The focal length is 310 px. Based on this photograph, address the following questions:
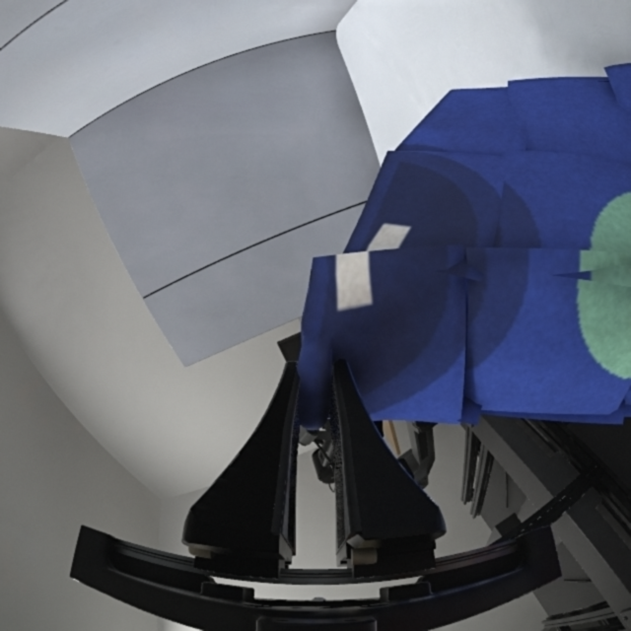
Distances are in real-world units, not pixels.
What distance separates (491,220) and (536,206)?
0.02m

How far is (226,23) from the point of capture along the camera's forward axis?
0.33m

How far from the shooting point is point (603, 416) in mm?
95

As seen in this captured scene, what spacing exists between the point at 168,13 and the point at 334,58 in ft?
1.33

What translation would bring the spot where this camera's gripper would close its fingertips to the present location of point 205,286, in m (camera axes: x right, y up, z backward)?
(-0.247, 0.089, -0.551)

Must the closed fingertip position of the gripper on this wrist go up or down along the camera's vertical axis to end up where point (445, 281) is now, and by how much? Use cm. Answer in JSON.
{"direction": "up", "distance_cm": 3.5}

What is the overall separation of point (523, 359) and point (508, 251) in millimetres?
45

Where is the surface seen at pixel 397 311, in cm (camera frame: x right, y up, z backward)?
(2.9, 0.2, -11.0)

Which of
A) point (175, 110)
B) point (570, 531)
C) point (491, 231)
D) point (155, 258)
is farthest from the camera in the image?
point (155, 258)

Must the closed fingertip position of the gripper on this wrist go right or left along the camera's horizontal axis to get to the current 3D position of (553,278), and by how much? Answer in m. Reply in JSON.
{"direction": "right", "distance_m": 0.075}

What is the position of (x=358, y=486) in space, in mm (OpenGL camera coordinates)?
(11, -42, -69)

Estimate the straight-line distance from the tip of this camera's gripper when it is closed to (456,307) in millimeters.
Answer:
60

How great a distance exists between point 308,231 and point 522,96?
1.894ft

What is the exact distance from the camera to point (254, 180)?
608mm

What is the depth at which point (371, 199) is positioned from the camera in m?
0.13

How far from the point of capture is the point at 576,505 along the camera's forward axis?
0.28 metres

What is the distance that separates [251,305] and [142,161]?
0.41 m

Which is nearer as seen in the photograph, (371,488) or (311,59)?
(371,488)

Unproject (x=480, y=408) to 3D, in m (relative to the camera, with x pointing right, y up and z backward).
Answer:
(0.074, -0.042, -0.124)

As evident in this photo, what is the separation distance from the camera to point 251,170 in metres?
0.60

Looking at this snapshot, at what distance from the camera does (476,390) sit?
12.1 cm

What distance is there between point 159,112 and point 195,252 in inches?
12.60

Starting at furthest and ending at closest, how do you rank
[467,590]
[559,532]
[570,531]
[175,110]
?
1. [175,110]
2. [559,532]
3. [570,531]
4. [467,590]

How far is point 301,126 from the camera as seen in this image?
581 millimetres

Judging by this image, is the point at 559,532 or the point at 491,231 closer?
the point at 491,231

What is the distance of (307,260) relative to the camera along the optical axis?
2.328 ft

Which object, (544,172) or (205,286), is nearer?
(544,172)
